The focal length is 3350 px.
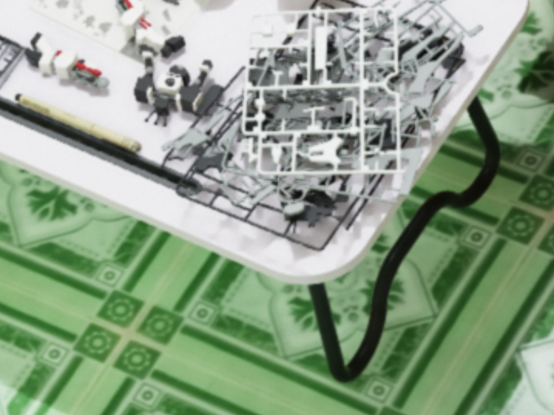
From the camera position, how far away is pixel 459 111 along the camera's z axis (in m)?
2.99

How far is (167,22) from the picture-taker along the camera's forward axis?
10.118 ft

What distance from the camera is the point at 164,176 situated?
299.4 centimetres

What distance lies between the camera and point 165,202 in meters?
2.97

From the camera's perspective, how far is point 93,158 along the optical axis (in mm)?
3006

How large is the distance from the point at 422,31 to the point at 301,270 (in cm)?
26.0

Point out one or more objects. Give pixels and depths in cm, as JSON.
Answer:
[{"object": "white parts runner", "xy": [320, 45], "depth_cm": 298.6}, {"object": "grey runner", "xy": [409, 176], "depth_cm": 289.7}]

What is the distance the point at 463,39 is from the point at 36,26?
399mm

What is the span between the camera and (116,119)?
3.03 m

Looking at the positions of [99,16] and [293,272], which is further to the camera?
[99,16]

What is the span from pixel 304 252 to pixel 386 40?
0.768ft

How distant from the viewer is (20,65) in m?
3.08

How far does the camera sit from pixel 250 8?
3.08 m

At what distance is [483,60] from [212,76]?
24.7cm

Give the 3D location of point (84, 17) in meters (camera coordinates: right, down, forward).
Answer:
(-0.178, -0.175, 3.100)

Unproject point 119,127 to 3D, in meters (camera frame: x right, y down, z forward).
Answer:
(-0.142, -0.072, 3.022)
